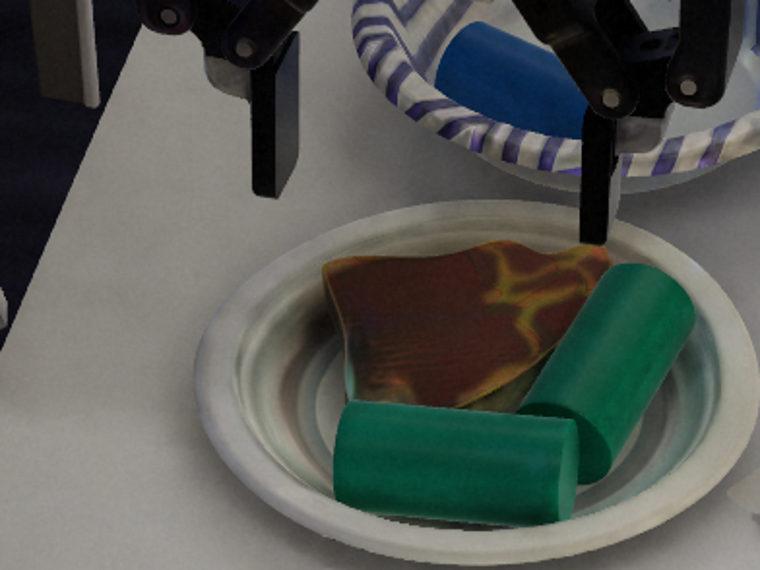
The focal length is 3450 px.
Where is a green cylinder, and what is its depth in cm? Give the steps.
Location: (539, 477)
Endpoints: (333, 454), (577, 476)
Size in the image = √((577 − 333)² + (476 − 454)²) = 245 px
Real size ≈ 6.4 cm
Depth = focal length × real size ÷ size in the image = 3450 × 6.4 ÷ 245 = 90.1 cm
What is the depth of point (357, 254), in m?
0.977
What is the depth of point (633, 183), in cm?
99.8
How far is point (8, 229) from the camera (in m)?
2.209
